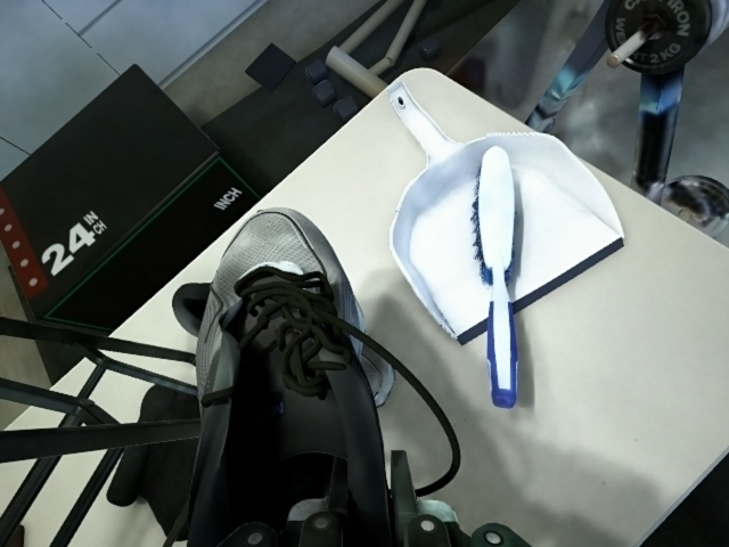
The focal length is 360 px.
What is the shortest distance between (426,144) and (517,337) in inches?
10.57

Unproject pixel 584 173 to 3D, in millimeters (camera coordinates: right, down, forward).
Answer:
(261, -118, 429)

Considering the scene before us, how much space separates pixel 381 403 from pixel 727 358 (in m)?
0.357

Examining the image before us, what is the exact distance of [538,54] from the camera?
5.196 feet

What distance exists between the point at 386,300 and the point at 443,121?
0.286 m

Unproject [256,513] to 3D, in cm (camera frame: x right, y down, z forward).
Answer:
(-5.3, 11.7, 17.8)

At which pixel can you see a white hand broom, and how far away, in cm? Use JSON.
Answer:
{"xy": [490, 202], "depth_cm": 40.6}

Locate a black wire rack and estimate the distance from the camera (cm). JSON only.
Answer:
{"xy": [43, 442], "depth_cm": 17.9}

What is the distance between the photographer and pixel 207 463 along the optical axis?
0.129 metres

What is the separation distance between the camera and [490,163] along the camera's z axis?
0.423m

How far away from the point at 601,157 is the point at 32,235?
2020 millimetres

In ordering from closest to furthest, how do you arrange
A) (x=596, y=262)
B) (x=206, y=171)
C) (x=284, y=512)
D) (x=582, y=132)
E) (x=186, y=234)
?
(x=284, y=512) < (x=596, y=262) < (x=206, y=171) < (x=186, y=234) < (x=582, y=132)

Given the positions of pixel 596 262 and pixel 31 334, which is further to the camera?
pixel 596 262

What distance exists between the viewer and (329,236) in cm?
52.5

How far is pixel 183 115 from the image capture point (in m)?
1.208

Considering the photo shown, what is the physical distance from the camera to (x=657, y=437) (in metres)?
0.362

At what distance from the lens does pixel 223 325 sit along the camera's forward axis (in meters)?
0.181

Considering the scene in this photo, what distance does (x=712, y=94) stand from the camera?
1.352m

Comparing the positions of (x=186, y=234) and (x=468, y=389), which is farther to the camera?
(x=186, y=234)
